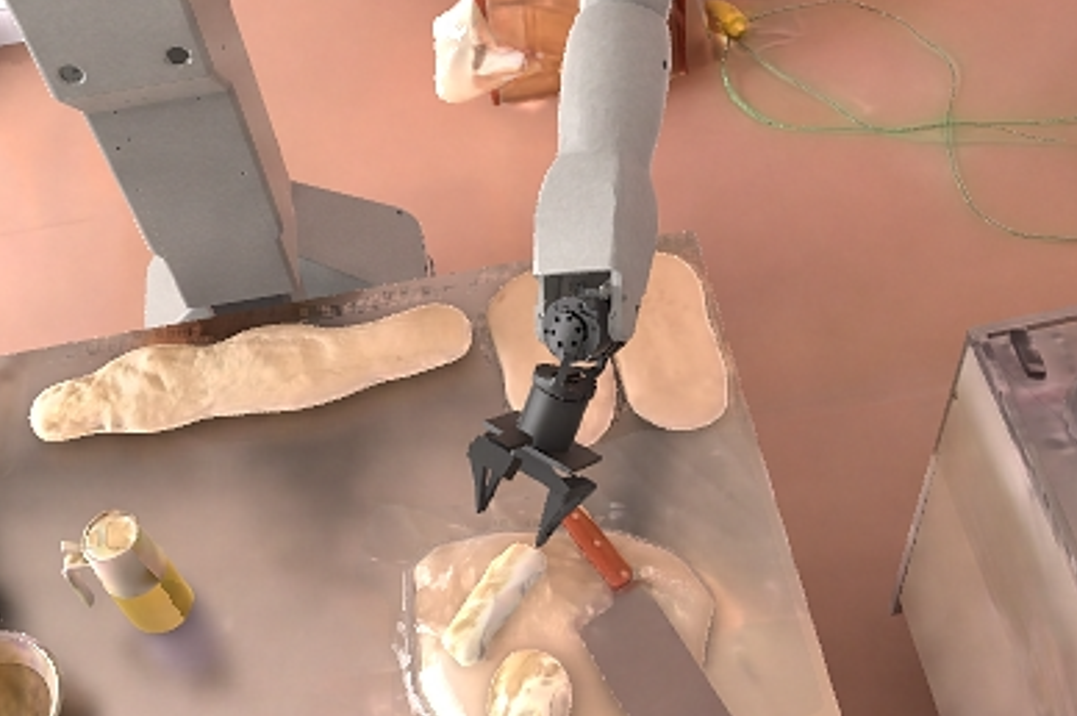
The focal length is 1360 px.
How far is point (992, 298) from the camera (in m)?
2.579
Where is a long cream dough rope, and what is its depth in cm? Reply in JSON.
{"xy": [215, 373], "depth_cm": 160.1}
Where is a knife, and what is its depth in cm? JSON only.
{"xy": [628, 661], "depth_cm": 131.8}
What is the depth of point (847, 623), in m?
2.233
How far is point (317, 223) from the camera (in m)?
2.252
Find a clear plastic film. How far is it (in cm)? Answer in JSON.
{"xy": [448, 711], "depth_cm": 133.2}
